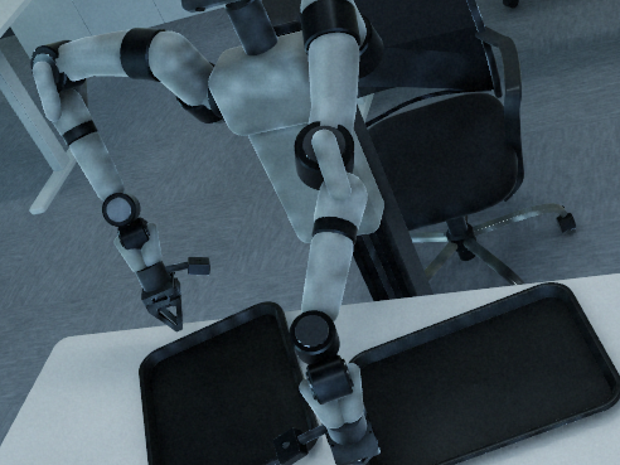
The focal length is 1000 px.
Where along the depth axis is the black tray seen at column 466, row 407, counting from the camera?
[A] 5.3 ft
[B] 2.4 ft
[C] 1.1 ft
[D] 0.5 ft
[A] 5.3 ft
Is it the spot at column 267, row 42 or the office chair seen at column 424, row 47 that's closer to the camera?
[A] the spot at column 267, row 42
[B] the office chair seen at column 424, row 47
[A] the spot at column 267, row 42
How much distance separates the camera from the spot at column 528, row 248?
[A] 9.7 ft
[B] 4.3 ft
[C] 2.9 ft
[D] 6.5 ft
[A] 9.7 ft
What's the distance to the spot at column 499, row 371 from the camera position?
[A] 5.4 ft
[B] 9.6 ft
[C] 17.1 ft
[A] 5.4 ft
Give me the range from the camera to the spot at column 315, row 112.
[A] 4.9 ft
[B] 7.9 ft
[A] 4.9 ft
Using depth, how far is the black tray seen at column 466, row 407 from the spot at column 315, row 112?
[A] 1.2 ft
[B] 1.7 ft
[B] 1.7 ft
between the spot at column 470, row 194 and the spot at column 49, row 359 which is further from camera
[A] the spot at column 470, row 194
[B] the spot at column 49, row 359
[A] the spot at column 470, row 194
